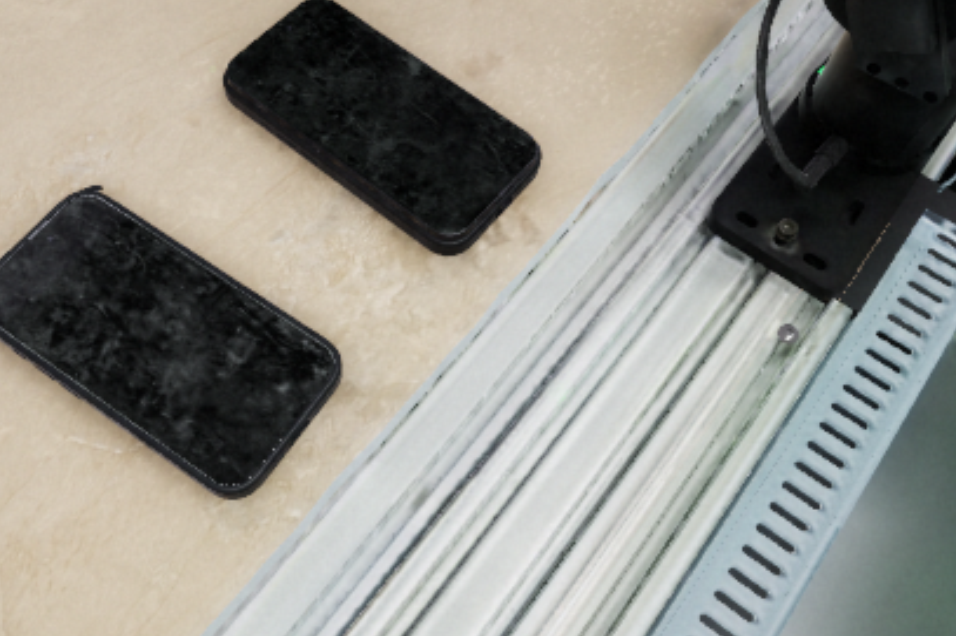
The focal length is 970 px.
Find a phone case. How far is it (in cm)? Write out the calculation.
Pixel: (83, 393)
Endpoints: (101, 413), (208, 262)
Size in pixels = √((208 - 101)² + (413 - 262)²) = 185 px
Real size ≈ 7.7 cm
Depth = focal length · real size / size in pixels = 970 · 7.7 / 185 = 40.4 cm
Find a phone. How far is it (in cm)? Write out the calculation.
Pixel: (198, 379)
Endpoints: (103, 403), (202, 265)
Size in pixels = √((202 - 103)² + (403 - 265)²) = 170 px
Real size ≈ 7.1 cm
Depth = focal length · real size / size in pixels = 970 · 7.1 / 170 = 40.5 cm
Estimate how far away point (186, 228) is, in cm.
44.6
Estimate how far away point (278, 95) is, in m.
0.462
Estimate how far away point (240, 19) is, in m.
0.509
